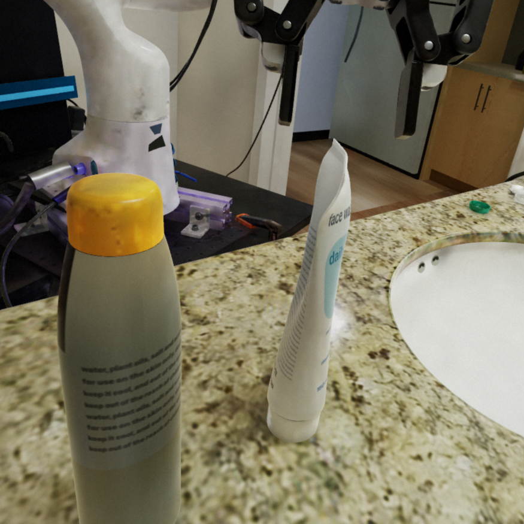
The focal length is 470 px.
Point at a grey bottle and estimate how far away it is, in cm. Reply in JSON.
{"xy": [112, 466], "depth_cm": 19.9}
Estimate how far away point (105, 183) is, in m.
0.17
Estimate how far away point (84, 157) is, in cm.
64.7
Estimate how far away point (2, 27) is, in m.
0.84
